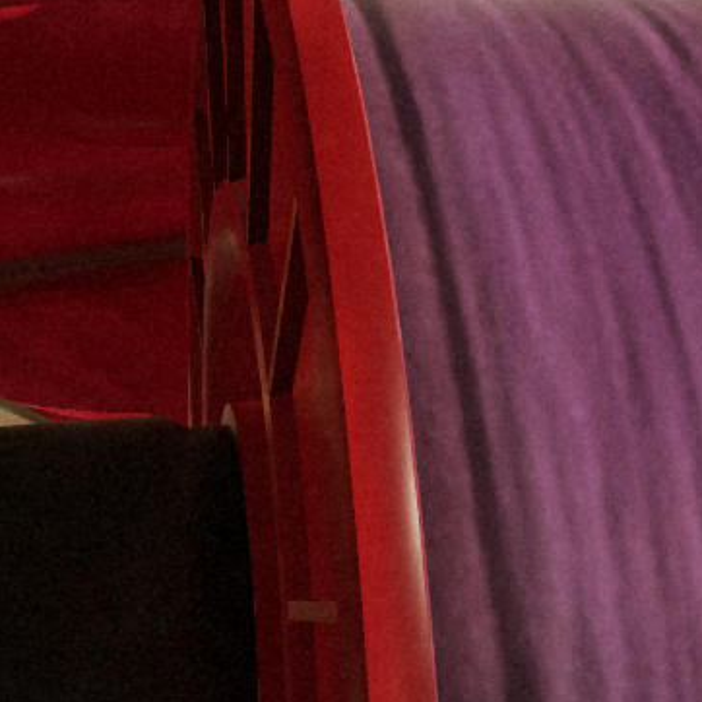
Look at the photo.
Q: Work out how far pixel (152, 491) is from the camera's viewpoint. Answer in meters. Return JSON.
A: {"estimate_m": 0.179}
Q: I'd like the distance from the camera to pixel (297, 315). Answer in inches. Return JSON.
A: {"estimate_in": 5.3}
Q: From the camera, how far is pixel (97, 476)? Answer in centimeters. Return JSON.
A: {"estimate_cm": 18.0}
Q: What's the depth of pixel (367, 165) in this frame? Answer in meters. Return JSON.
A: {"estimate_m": 0.113}
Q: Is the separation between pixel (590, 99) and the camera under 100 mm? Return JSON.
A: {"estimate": false}
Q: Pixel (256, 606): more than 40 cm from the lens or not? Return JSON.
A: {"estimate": false}
